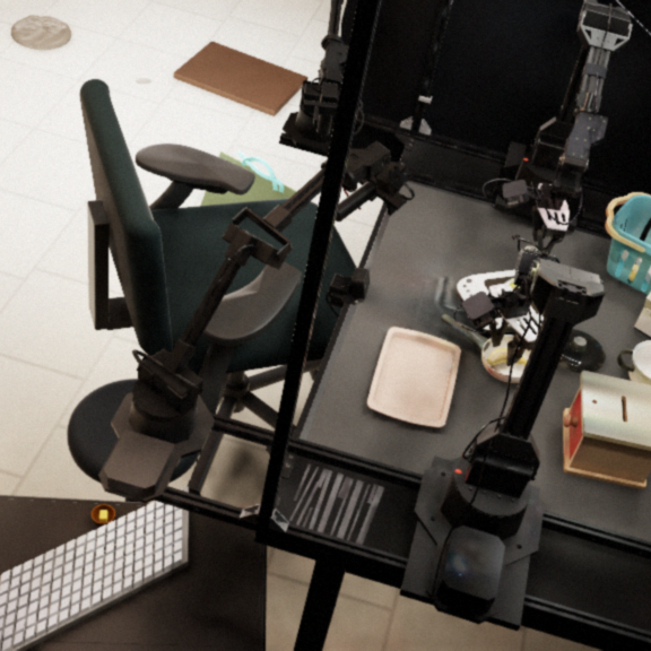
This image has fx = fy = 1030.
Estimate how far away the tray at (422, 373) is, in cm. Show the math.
Actual span: about 14.6 cm
Opposite edges: (376, 367), (454, 387)
Apparent span = sqrt((454 - 376)^2 + (387 - 367)^2) = 81 px
Distance from the camera = focal length * actual span / apparent span = 1030 * 14.6 / 81 = 185.7 cm
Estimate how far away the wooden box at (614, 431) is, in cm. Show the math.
Actual span: about 18.4 cm
Opposite edges: (604, 481), (626, 379)
Apparent span = sqrt((626 - 604)^2 + (481 - 379)^2) = 104 px
Distance from the camera = focal length * actual span / apparent span = 1030 * 18.4 / 104 = 182.2 cm
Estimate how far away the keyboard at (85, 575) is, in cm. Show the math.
Actual span: about 13.9 cm
Opposite edges: (68, 541), (103, 610)
Apparent span = sqrt((103 - 68)^2 + (610 - 541)^2) = 77 px
Distance from the camera = focal length * actual span / apparent span = 1030 * 13.9 / 77 = 185.9 cm
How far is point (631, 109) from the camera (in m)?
2.344
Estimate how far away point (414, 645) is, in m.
2.355
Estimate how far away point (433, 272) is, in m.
2.123
